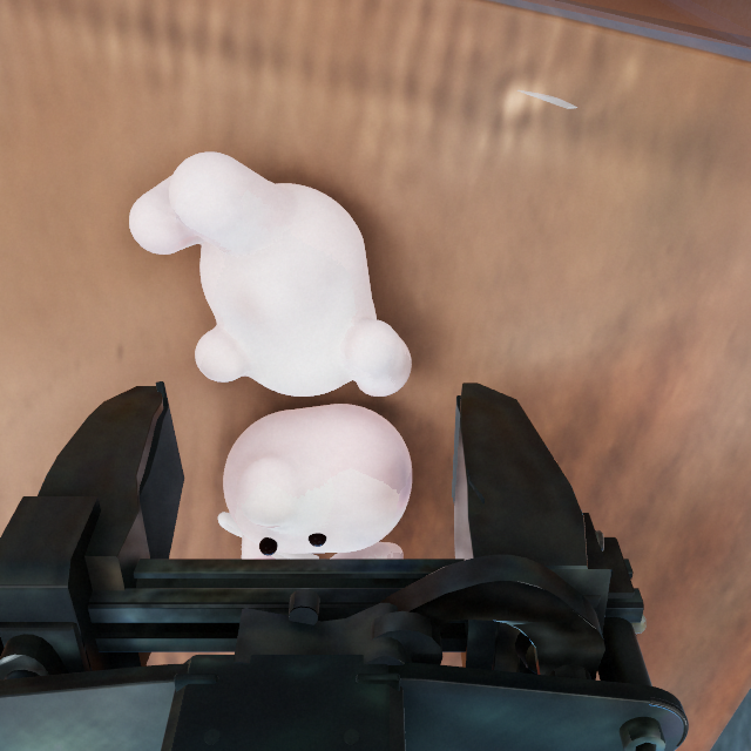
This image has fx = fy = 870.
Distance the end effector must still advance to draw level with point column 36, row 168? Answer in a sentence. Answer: Counting only the direction the gripper points, point column 36, row 168 is ahead of the jaw tips by 2.1 centimeters.
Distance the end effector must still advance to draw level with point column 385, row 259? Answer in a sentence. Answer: Counting only the direction the gripper points, point column 385, row 259 is ahead of the jaw tips by 2.2 centimeters.
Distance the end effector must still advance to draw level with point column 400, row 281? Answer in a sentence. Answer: Counting only the direction the gripper points, point column 400, row 281 is ahead of the jaw tips by 2.2 centimeters.
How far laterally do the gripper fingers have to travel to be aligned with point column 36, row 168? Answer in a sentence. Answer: The TCP must translate sideways to align with point column 36, row 168, by 5.2 centimeters to the left.
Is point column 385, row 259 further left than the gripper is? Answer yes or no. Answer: no
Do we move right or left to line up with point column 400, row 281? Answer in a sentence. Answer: Horizontally, point column 400, row 281 is offset from the gripper to the right.
